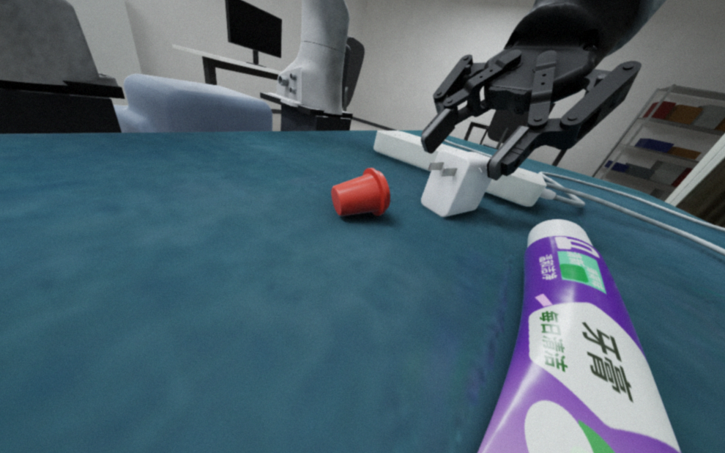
How far into the scene is the power strip cord near (562, 177), counting from the camera?
approx. 52 cm
How far does the small red cup near (349, 196) lie from the point of view of this shot?
approx. 14 cm
Which is farther away in this picture, the surface at (351, 231) or the white adapter near (463, 179)?
the white adapter near (463, 179)
Give me the depth of the surface at (56, 141).
approx. 16 cm
